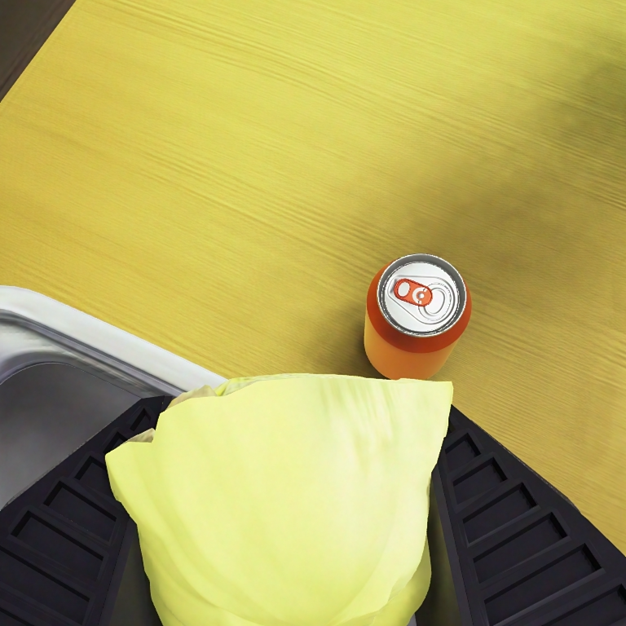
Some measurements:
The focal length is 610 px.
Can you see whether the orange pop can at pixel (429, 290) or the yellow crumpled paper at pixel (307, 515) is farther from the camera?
The orange pop can

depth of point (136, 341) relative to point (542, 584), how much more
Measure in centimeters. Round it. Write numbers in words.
Twelve centimetres

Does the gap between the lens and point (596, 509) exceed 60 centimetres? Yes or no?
No

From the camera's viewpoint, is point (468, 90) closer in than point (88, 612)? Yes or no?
No

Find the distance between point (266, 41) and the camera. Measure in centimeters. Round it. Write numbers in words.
Fifty-eight centimetres

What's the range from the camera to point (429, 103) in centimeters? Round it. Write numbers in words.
Fifty-five centimetres

